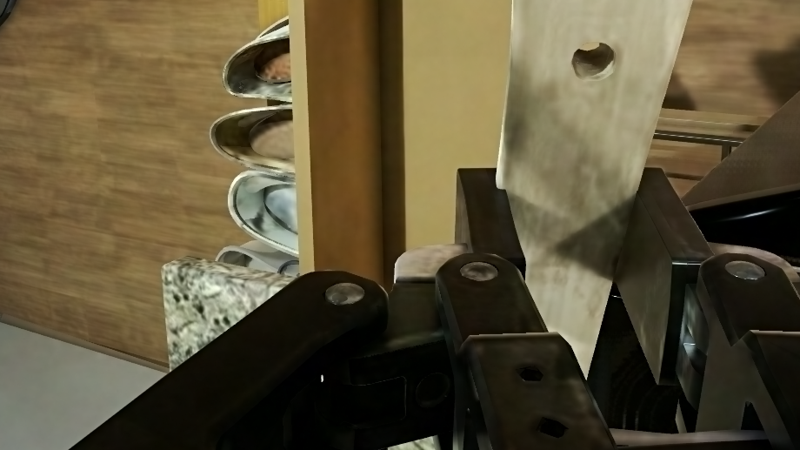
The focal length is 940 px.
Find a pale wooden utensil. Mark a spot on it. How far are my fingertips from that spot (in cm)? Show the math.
Where the fingertips would meet: pixel (552, 219), depth ≈ 17.3 cm
Pale wooden utensil: pixel (600, 129), depth ≈ 14.9 cm
Ahead = object depth − fingertip depth = 14.9 − 17.3 = -2.4 cm
Right of the fingertips ≈ 0.4 cm
Down from the fingertips ≈ -1.5 cm
Straight-line distance = √(ahead² + right² + down²) = √((-2.4)² + 0.4² + (-1.5)²) = 2.9 cm
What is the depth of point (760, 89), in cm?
118.2
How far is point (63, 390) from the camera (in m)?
1.776
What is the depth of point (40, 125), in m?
1.900
